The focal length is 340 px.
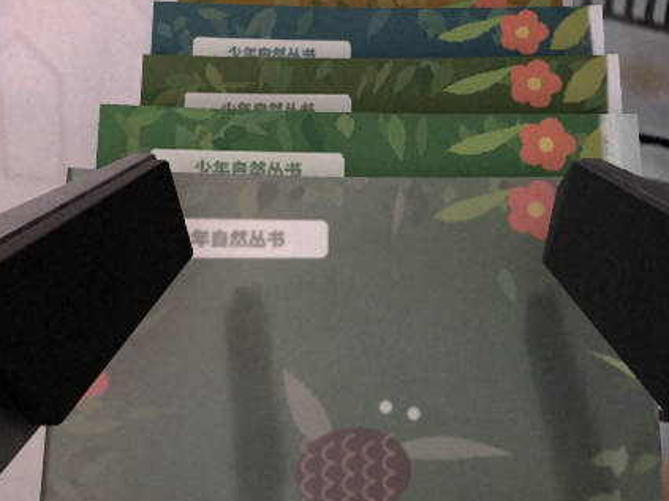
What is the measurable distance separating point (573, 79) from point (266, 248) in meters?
0.124

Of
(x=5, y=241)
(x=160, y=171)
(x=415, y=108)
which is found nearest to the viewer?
(x=5, y=241)

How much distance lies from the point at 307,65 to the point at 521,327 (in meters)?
0.116

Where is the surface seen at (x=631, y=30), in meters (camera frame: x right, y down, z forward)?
(0.157, -0.116, 0.159)

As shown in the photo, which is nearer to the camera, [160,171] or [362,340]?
[160,171]

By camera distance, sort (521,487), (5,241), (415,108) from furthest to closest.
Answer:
(415,108) → (521,487) → (5,241)

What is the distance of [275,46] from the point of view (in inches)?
5.17

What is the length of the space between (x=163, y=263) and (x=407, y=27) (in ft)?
0.405

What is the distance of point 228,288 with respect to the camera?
0.106 meters

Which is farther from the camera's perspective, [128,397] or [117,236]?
[128,397]

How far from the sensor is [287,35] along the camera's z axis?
0.131 m

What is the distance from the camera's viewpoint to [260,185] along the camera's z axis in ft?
0.353

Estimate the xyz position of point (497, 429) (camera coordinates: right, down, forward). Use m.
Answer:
(0.050, 0.053, 0.101)

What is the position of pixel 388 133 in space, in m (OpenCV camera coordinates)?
(0.019, -0.039, 0.111)

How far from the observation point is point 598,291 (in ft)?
0.186

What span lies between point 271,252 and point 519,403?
8.8cm

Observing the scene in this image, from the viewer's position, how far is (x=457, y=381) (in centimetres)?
10.3

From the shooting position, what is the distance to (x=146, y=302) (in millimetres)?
65

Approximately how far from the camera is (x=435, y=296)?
0.104 meters

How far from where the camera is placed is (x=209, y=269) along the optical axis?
0.106m

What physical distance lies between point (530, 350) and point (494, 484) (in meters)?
0.041

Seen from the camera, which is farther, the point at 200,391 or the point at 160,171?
the point at 200,391

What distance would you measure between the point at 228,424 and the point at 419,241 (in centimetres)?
7.8
